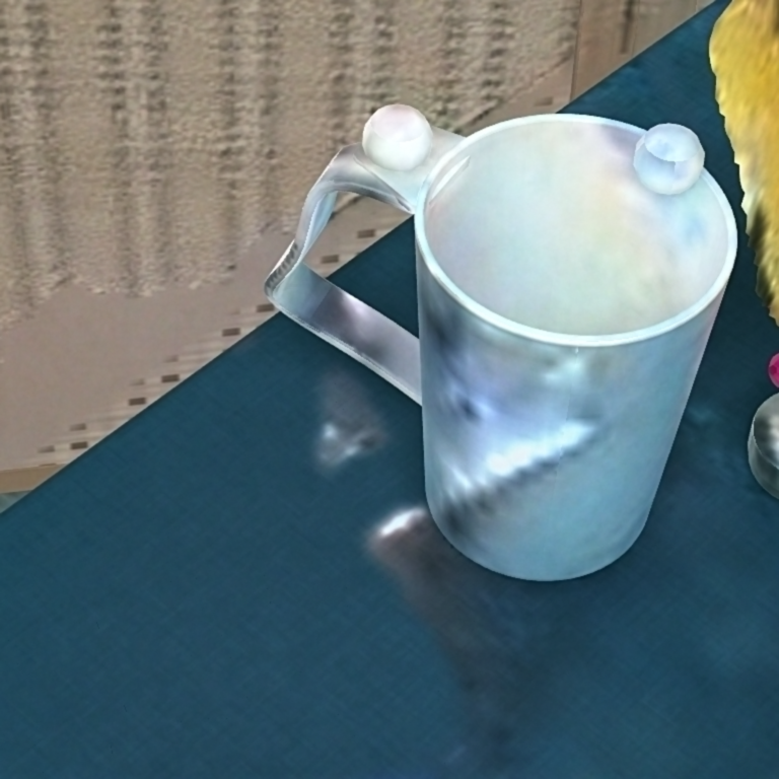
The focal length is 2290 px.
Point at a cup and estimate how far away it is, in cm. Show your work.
Position in the image: (571, 259)
Edge pixels: (289, 246), (692, 384)
Size in pixels = sqrt((692 - 289)**2 + (384 - 246)**2) = 426 px
Physical size ~ 10.8 cm
Depth = focal length * physical size / size in pixels = 2290 * 10.8 / 426 = 58.1 cm
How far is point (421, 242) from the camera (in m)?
0.55
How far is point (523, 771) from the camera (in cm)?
58.0
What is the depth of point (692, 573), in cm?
62.3
